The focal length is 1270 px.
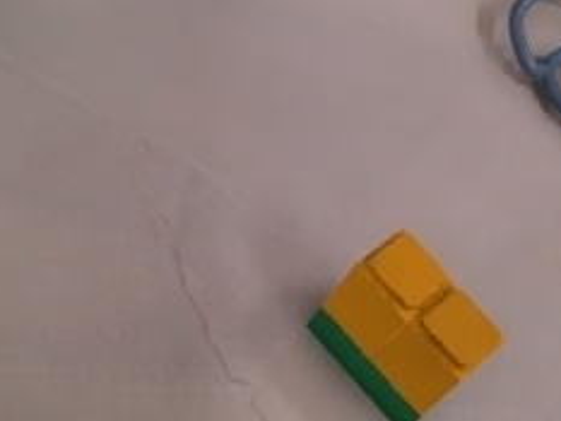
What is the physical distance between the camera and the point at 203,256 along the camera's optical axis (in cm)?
56.6

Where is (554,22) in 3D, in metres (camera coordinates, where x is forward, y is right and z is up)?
(0.723, 0.158, 0.108)

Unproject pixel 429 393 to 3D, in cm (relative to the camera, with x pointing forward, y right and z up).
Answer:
(52.5, 6.2, -7.6)

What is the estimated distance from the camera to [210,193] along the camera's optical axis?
584 mm

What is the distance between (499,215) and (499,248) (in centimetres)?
2.0

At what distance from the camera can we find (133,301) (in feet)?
1.781

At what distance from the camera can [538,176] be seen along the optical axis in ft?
2.158

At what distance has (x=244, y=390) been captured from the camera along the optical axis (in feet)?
1.768

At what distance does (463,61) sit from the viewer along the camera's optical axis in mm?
683

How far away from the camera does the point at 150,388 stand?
52.5 cm

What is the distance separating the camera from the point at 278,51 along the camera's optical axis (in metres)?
0.642

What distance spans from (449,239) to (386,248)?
103 millimetres
